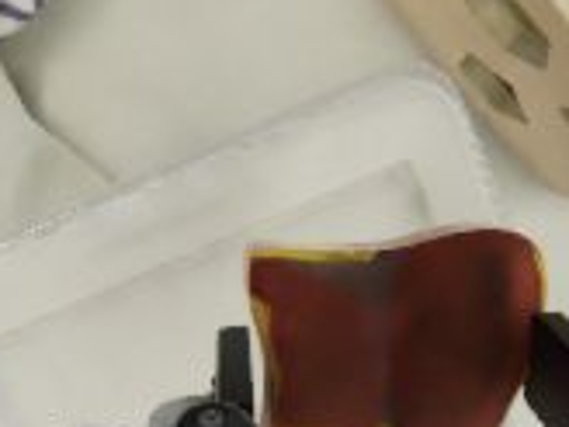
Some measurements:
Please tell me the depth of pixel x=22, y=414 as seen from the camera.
Roughly 9.7 in from the viewpoint.
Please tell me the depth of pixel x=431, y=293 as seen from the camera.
Roughly 6.3 in from the viewpoint.
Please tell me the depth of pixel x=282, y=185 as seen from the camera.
Roughly 9.4 in from the viewpoint.
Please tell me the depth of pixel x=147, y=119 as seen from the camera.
Roughly 13.9 in from the viewpoint.
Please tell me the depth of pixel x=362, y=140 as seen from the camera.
Roughly 9.4 in from the viewpoint.
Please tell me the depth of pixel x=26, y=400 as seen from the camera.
Roughly 9.7 in from the viewpoint.
